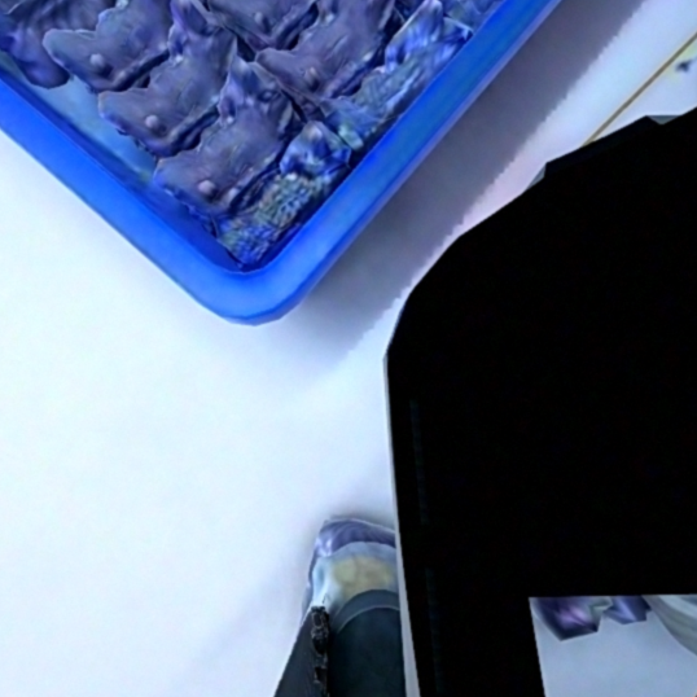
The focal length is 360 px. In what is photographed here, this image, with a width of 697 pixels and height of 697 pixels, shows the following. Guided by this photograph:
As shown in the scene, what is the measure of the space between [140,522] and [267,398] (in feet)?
0.240

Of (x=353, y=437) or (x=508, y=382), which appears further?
(x=353, y=437)

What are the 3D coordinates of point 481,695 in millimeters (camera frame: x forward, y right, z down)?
(15, 5, 13)

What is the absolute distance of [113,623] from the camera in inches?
5.79

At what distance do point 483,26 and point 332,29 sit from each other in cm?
7.1

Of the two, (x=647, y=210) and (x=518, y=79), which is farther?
(x=518, y=79)

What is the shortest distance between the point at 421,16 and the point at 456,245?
0.164m

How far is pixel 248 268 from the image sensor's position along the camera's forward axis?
142mm

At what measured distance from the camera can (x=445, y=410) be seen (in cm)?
1.8

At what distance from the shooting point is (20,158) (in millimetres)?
156

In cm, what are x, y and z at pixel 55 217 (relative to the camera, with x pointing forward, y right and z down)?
(15.6, -13.9, -6.3)

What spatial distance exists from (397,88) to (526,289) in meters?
0.165

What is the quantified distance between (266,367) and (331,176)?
0.273 feet

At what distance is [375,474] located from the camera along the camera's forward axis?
158mm

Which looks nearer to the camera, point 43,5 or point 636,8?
point 43,5

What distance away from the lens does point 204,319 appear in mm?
157

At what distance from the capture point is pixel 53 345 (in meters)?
0.152

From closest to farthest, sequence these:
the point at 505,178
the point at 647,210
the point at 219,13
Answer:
the point at 647,210 < the point at 219,13 < the point at 505,178

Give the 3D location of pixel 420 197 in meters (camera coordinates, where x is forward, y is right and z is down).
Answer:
(0.168, 0.033, -0.072)

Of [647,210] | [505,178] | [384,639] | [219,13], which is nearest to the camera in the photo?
[647,210]

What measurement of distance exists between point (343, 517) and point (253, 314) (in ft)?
0.334

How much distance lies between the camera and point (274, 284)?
0.097 metres

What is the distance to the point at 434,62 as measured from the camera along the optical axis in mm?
136
